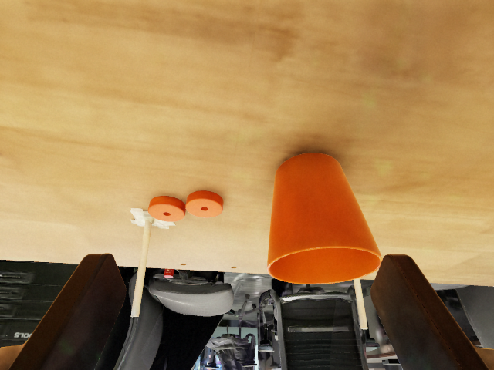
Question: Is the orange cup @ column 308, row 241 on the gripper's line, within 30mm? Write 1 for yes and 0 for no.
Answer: 0

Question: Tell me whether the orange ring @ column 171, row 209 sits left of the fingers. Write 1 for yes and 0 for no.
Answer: 1

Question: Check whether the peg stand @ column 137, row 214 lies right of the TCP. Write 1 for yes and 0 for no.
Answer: 0

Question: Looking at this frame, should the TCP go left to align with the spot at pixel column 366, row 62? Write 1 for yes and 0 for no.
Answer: 0

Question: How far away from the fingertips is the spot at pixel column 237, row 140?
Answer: The straight-line distance between the gripper tips and the spot at pixel column 237, row 140 is 117mm.

